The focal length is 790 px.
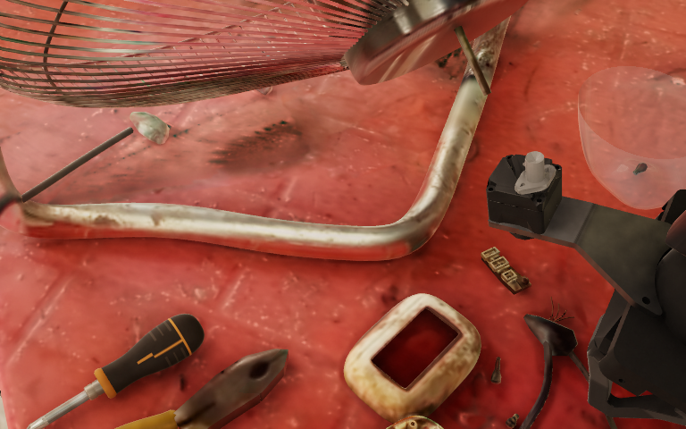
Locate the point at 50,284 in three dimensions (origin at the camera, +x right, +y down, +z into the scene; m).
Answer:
(-0.190, 0.046, 0.513)

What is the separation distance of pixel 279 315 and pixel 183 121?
0.628ft

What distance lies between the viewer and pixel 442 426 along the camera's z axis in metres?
0.46

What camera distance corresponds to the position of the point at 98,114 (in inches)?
24.11

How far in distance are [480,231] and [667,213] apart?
0.21m

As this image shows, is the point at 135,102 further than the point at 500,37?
No

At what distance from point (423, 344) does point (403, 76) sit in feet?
0.83

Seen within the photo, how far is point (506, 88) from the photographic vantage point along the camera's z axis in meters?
0.65

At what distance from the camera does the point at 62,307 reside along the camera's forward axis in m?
0.50

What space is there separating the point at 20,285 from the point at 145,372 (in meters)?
0.12

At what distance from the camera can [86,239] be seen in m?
0.54

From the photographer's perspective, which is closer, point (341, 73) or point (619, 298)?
point (619, 298)

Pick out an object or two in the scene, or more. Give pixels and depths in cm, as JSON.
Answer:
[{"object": "small contact strip", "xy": [513, 285], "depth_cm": 52.3}, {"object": "yellow handled pliers", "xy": [252, 386], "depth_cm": 46.3}, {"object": "dark grey electric cable", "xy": [556, 346], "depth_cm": 49.2}]

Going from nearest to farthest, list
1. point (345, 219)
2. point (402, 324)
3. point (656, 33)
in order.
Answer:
point (402, 324) < point (345, 219) < point (656, 33)

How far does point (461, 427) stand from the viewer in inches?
18.26

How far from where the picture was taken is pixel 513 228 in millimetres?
338

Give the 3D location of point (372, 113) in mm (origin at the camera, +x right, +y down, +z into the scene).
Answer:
(24, -80, 626)

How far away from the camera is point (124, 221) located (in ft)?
1.72
